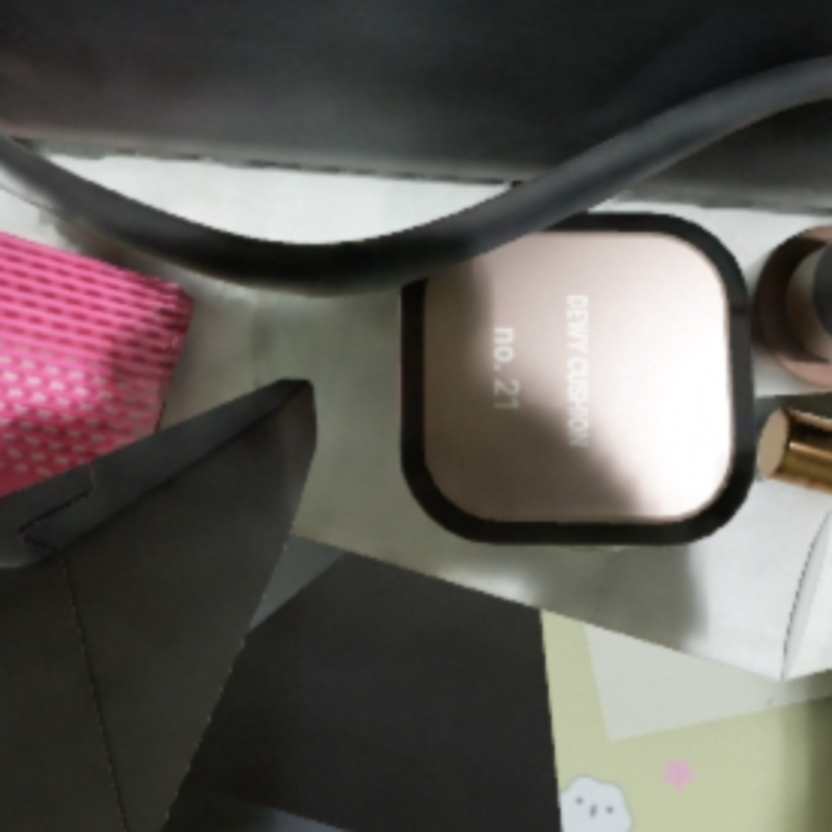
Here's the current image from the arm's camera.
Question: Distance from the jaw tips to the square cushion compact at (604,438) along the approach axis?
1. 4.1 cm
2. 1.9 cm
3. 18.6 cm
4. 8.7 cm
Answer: 2

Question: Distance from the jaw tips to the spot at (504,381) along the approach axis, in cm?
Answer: 2.3 cm

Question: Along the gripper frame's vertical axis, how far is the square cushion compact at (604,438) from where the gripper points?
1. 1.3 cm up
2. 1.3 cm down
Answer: 2

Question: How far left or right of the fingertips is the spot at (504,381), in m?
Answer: 0.017 m to the left

